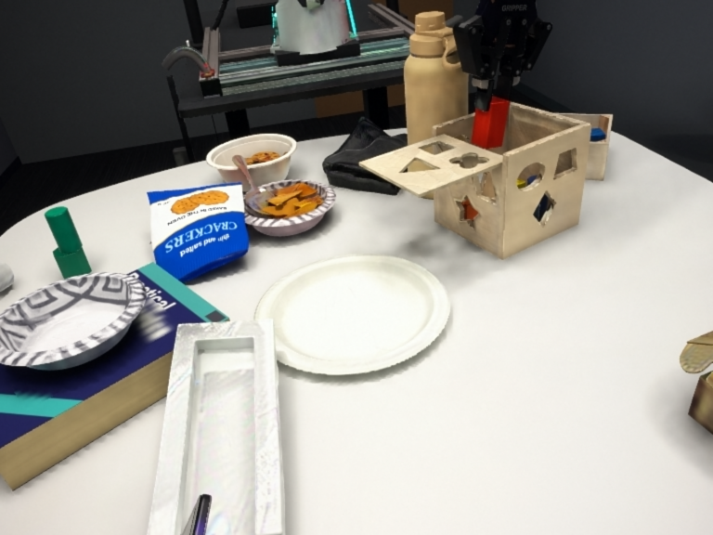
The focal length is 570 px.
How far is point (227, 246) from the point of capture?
2.449 ft

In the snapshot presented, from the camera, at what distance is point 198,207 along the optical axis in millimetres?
796

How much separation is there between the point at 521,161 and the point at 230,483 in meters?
0.46

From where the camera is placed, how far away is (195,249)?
752mm

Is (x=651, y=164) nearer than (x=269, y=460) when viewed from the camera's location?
No

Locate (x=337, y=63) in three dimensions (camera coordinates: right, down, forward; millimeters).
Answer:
(-38, -409, 1147)

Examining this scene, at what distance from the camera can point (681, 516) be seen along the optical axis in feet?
1.37

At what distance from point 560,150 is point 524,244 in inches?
4.84

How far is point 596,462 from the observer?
463mm

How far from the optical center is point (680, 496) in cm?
43.1

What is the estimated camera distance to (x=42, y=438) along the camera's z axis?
0.50m

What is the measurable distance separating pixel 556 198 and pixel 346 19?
666mm

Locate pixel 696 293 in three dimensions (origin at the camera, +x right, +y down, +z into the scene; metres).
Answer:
(0.375, 0.029, 0.629)

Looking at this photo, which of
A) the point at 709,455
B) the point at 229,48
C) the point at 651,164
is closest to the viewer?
the point at 709,455

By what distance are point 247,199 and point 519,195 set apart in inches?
15.78

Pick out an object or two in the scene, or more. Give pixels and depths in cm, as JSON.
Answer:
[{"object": "green cylindrical toy block", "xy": [58, 215], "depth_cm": 73.5}, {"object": "wooden shape sorter", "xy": [563, 159], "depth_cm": 74.7}, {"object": "patterned bowl", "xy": [41, 323], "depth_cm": 60.8}, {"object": "red block", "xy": [496, 117], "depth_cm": 69.7}, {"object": "white paper plate", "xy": [340, 309], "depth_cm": 66.4}]

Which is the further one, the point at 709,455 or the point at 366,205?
the point at 366,205

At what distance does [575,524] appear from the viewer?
420mm
